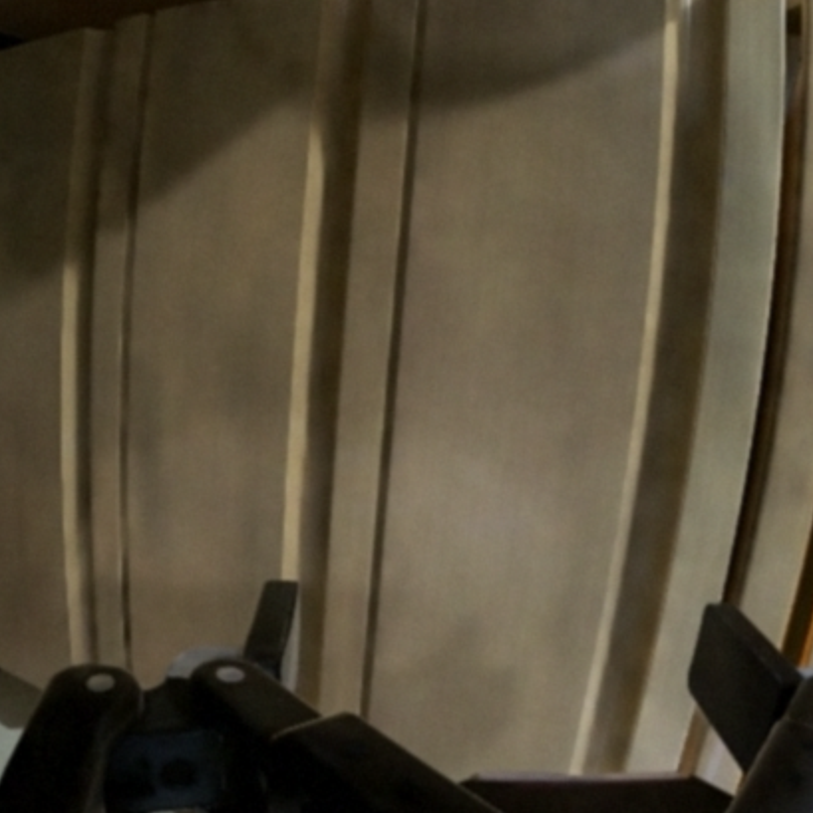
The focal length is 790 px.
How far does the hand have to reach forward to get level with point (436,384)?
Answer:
It's 14.0 cm.
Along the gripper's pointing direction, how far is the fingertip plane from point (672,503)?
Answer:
Around 10.7 cm forward.
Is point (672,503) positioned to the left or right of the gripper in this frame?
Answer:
Right!
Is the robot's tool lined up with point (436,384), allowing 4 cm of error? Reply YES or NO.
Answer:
YES.
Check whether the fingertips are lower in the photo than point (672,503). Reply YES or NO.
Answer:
YES.
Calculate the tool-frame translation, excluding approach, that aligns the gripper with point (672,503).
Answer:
It's 8.3 cm right and 1.0 cm down in the gripper's frame.
